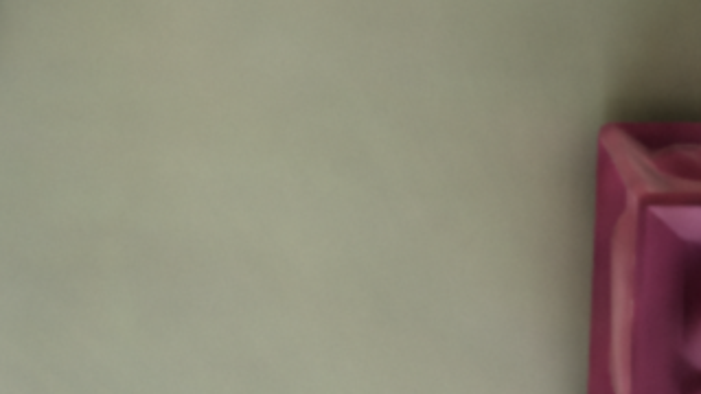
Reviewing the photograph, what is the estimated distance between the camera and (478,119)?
10.39 inches

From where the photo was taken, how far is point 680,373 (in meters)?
0.22

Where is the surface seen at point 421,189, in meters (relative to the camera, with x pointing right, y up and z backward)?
(0.011, 0.001, -0.267)

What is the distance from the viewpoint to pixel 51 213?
27.2 centimetres

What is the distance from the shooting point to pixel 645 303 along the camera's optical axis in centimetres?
21.1

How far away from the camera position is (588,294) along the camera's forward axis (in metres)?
0.27

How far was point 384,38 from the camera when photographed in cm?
26.2

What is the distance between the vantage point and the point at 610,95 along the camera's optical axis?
0.26 metres

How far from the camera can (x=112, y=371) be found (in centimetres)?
27.7

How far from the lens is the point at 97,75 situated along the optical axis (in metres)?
0.27
